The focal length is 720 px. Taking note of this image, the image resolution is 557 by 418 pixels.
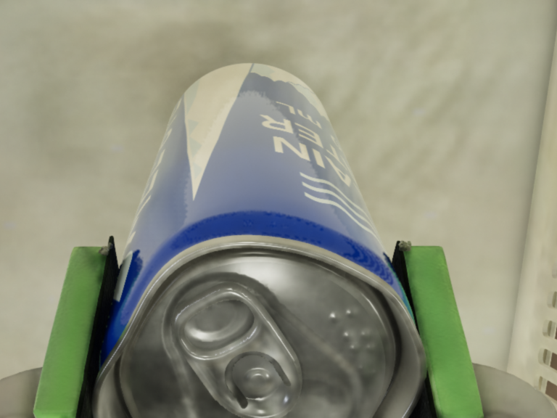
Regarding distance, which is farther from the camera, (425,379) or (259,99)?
(259,99)

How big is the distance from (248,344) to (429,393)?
0.091 feet

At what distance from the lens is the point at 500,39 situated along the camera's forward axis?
247 mm

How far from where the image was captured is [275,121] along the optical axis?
158 millimetres

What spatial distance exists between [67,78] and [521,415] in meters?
0.19

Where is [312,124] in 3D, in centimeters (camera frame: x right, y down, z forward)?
(0.8, -2.0, 17.0)

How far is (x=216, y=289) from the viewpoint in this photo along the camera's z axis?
0.349 feet

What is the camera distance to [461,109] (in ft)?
0.84

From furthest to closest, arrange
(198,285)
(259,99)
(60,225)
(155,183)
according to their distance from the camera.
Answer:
(60,225), (259,99), (155,183), (198,285)

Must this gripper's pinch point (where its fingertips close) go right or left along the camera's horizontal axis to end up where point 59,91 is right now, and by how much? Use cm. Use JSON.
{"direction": "left", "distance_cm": 7.2}

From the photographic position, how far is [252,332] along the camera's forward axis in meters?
0.11

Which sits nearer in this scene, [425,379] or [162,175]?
[425,379]

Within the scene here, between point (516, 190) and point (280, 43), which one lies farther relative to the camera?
point (516, 190)

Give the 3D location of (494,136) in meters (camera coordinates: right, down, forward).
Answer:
(0.077, -0.026, 0.260)

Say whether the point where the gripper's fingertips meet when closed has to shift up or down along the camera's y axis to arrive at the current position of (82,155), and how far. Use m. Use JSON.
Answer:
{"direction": "up", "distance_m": 0.031}

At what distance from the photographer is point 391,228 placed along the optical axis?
272 millimetres

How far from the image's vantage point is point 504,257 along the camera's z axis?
0.28 meters

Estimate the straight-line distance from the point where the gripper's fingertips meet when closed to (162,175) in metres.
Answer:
0.03

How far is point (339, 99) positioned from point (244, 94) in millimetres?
80

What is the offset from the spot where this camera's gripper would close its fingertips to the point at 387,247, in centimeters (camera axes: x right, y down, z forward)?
(4.6, 0.3, 13.4)

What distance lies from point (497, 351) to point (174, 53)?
0.17 meters

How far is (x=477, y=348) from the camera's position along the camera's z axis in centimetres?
29.3

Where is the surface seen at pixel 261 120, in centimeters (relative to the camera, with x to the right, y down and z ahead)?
(-0.4, -1.9, 15.7)

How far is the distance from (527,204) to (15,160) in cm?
18.8

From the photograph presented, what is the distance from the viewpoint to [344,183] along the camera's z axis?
13.8 centimetres

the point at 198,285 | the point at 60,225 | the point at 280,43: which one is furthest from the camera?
the point at 60,225

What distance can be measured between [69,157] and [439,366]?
7.15 inches
